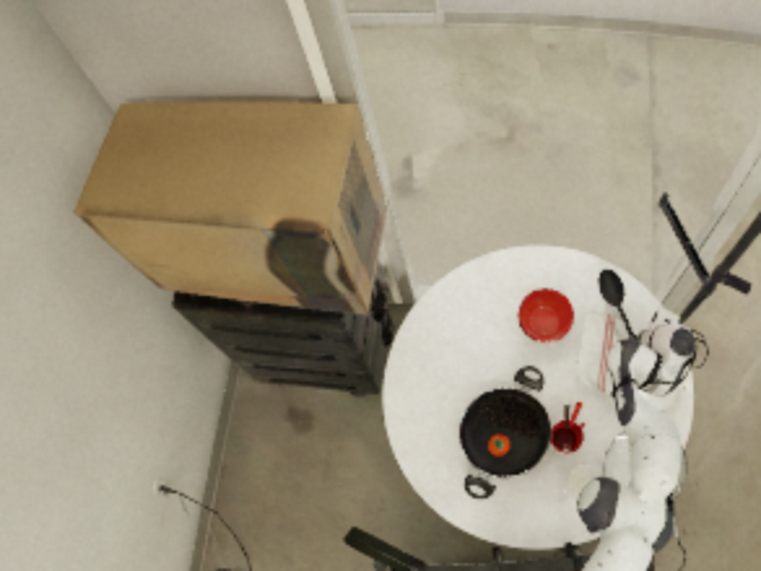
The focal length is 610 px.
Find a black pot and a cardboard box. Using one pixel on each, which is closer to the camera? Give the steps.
Black pot: pixel (525, 447), depth ≈ 158.8 cm
Cardboard box: pixel (320, 234), depth ≈ 120.0 cm
Compare the depths: 120.0 < 158.8
Closer to the camera: cardboard box
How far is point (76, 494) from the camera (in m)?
1.457
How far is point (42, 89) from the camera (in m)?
1.293
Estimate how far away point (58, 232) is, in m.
1.403
